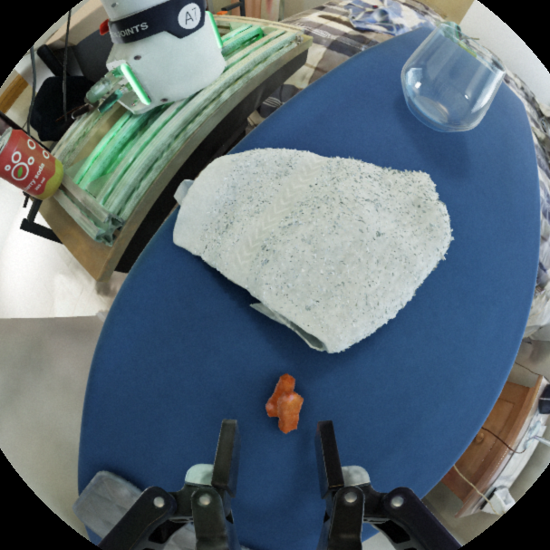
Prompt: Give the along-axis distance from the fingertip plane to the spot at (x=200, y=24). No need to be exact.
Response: 16 cm

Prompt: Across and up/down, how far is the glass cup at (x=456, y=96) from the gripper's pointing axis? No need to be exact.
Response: right: 14 cm / up: 21 cm

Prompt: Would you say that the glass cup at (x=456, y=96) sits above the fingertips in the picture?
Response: yes

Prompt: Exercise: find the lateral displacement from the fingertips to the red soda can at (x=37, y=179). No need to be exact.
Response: left: 31 cm

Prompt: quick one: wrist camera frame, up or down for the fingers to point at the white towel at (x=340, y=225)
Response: up

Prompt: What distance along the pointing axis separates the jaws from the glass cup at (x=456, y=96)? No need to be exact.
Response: 8 cm

